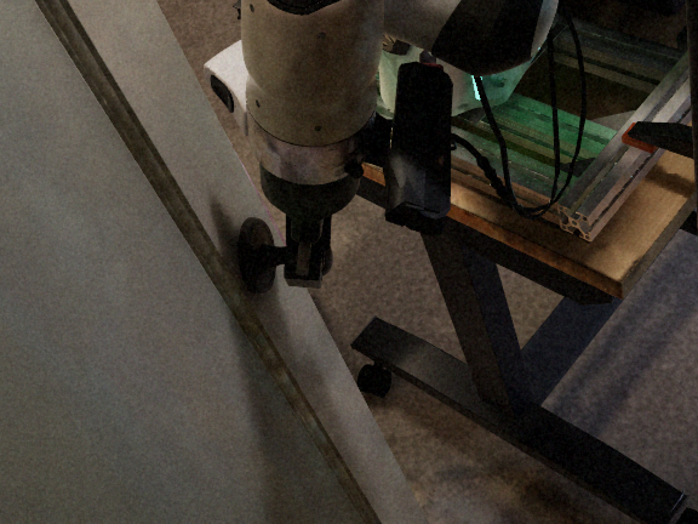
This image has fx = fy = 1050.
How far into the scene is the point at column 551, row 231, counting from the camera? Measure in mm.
The camera is 1079 mm from the point at column 551, row 231.
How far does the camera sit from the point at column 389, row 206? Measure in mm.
Depth: 713 mm.
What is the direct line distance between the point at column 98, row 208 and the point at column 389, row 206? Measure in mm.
Around 193 mm.
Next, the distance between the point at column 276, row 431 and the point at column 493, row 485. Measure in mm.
About 815 mm, straight-line.
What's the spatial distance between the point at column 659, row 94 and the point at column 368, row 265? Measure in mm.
Estimated: 999 mm.
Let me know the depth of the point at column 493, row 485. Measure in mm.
Depth: 1686 mm.
